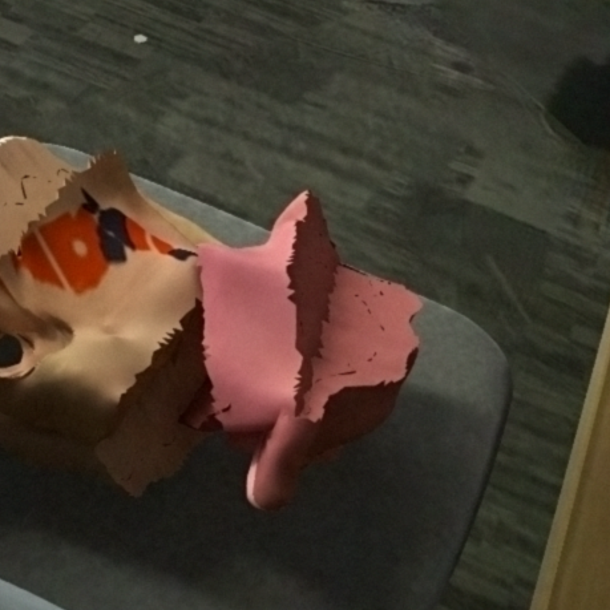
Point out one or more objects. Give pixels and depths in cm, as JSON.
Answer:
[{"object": "pink shirt", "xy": [274, 340], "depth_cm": 49.3}]

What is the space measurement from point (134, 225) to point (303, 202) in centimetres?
10.6

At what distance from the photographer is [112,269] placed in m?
0.51

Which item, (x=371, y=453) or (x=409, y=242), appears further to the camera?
(x=409, y=242)

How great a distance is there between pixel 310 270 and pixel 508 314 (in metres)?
1.04

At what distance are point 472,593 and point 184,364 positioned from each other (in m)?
0.76

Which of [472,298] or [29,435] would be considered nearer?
[29,435]

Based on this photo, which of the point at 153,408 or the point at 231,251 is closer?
the point at 231,251

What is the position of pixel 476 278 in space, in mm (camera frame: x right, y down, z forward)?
(297, -46, 1569)

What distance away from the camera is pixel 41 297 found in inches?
19.78

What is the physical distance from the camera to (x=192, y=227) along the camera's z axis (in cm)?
59.5

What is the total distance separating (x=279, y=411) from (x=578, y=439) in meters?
0.17

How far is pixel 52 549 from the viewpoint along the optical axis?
54.8 cm

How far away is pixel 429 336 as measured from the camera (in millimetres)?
709

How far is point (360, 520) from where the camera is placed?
0.58 metres

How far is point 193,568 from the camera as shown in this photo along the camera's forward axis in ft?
1.80

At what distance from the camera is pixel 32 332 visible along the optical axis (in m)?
0.51

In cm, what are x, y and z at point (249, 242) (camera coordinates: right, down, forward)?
(-4.6, -5.2, 75.7)
